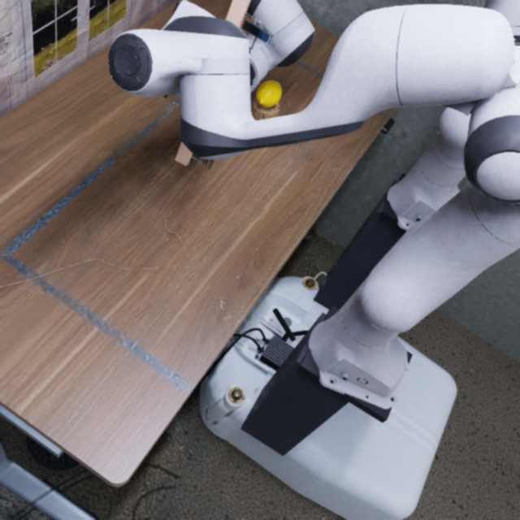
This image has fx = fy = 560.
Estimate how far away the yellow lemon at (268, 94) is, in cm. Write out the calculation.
Real size ~ 6.3 cm
Opposite edges: (268, 80), (268, 107)
Apparent size = 107 - 80 = 27 px
Depth = focal length * real size / apparent size = 560 * 6.3 / 27 = 130.7 cm
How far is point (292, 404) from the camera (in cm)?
131.6
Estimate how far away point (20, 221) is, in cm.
117.0
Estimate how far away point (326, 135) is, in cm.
69.1
